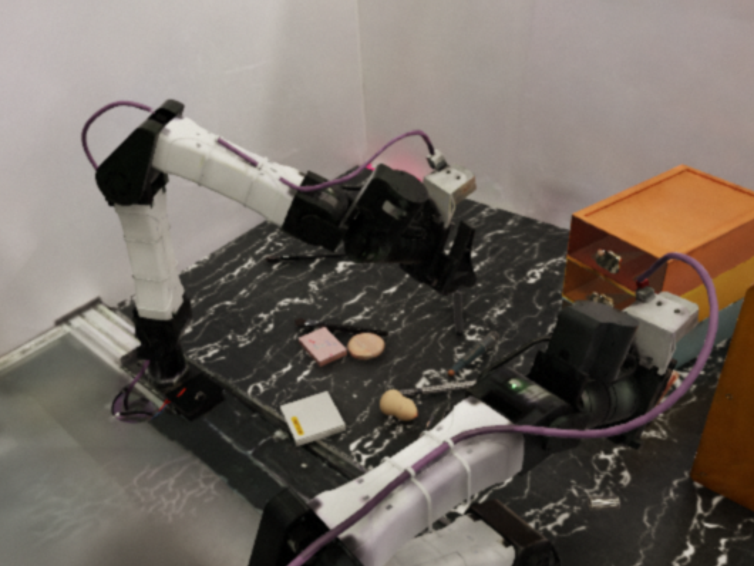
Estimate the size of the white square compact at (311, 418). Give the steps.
Real size ~ 7.8 cm
Edges: (287, 426), (337, 410)
Size in the image = sqrt((337 - 287)**2 + (426 - 410)**2) = 52 px
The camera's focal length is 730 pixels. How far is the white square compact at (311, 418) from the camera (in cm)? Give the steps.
Distance from the camera = focal length * real size / size in the image = 730 * 7.8 / 52 = 109.5 cm
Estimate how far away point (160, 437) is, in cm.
108.7
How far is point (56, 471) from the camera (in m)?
1.056
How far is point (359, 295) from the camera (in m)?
1.316
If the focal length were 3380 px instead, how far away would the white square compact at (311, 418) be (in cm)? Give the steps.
Distance from the camera = focal length * real size / size in the image = 3380 * 7.8 / 52 = 507.0 cm
